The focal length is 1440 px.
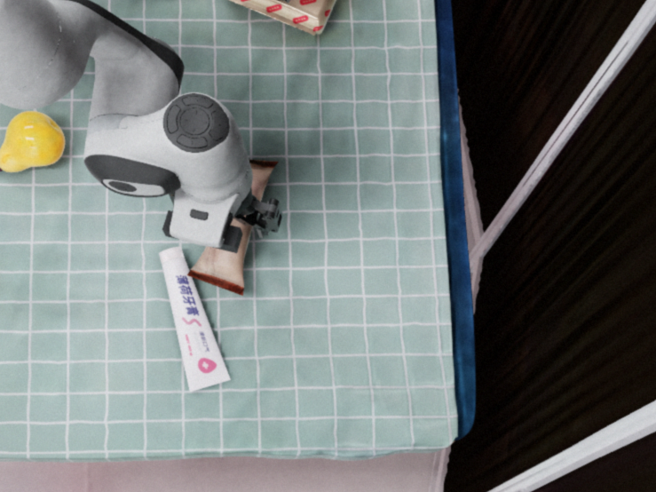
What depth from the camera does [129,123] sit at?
5.263 feet

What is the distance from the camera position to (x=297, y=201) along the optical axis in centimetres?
194.1

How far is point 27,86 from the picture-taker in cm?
140.3

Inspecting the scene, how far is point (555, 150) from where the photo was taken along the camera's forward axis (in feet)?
6.626

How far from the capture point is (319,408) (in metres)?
1.863

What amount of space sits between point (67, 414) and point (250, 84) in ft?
1.669

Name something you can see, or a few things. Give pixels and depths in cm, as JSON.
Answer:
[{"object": "yellow pear", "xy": [33, 147], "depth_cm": 186.0}, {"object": "white toothpaste tube", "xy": [204, 357], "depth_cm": 185.8}]

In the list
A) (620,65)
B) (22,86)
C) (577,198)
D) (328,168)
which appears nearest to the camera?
(22,86)

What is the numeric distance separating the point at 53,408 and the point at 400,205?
53.0 centimetres

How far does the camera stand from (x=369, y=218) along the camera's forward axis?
1.944 metres

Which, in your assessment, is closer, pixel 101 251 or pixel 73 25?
pixel 73 25

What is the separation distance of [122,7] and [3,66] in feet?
2.119

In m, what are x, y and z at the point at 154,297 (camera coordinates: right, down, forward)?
(-0.227, 0.067, 1.888)

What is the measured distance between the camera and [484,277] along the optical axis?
8.122 feet

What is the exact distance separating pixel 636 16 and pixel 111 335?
767mm

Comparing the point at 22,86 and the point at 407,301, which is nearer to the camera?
the point at 22,86

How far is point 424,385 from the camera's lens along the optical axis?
6.172ft

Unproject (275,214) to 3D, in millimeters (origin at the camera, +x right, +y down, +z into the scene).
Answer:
(-65, -39, 1797)
